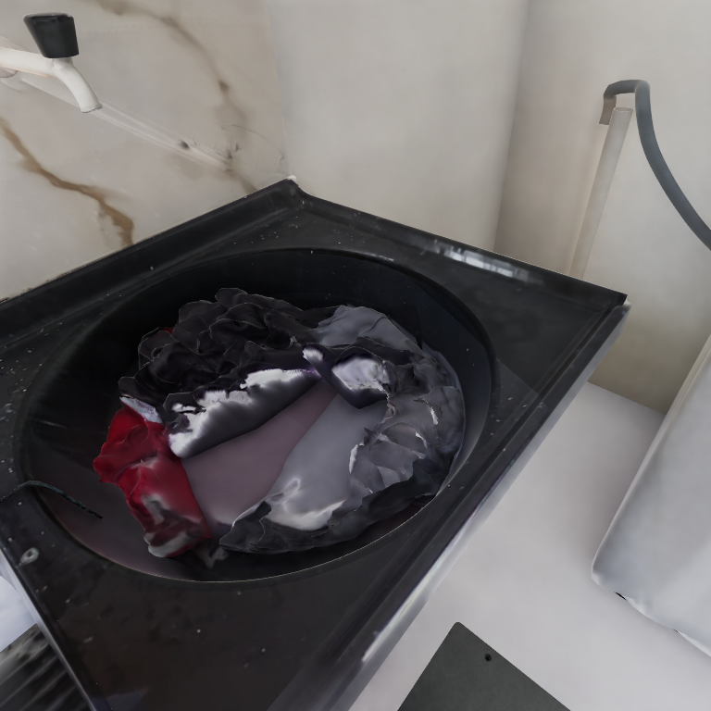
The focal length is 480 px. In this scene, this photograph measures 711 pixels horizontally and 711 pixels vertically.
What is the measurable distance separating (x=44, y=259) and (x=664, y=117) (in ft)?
4.156

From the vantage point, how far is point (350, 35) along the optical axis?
77.0 cm

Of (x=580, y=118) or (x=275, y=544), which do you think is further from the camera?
(x=580, y=118)

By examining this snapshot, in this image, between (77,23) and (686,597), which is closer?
(77,23)

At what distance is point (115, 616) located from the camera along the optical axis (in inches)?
12.28

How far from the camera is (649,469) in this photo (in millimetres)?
828

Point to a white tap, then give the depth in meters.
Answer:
(45, 66), 0.400 meters

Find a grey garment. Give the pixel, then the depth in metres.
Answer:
[371, 477], 0.476 metres

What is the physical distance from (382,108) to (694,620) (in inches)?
45.41

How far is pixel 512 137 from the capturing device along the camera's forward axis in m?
1.334

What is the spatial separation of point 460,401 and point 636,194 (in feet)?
3.315

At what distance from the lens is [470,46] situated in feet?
3.371

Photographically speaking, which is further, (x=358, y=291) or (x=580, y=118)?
(x=580, y=118)

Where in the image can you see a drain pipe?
[606, 176]

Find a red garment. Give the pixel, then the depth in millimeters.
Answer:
(175, 505), 453 millimeters

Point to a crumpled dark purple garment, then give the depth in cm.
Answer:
(365, 369), 46.0 cm

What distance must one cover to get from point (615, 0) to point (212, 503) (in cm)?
128.7

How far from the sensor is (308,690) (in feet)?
0.885

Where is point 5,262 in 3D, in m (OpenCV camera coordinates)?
(-0.389, -0.103, 0.528)

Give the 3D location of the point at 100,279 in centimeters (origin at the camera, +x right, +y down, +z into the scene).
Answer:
(-32.2, -9.6, 59.9)

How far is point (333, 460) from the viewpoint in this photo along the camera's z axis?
19.43 inches

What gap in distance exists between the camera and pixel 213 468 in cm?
51.3
